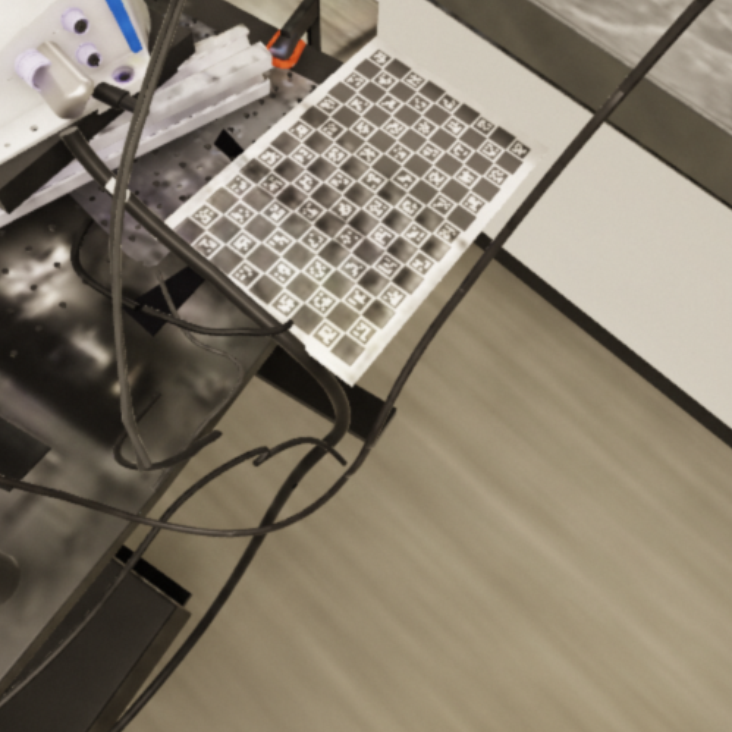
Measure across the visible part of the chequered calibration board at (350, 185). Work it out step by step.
Physical size ≈ 20.1 cm
Opposite edges: (276, 124), (450, 269)
Size in the image = √((450 − 276)² + (269 − 124)²) = 226 px
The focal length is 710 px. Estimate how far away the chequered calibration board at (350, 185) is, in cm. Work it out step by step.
Depth = focal length × physical size / size in the image = 710 × 20.1 / 226 = 63.1 cm
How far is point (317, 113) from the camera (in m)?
0.631
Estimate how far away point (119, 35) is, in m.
0.531
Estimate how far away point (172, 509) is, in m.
0.480
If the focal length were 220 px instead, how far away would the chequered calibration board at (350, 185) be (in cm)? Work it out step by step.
Depth = focal length × physical size / size in the image = 220 × 20.1 / 226 = 19.6 cm
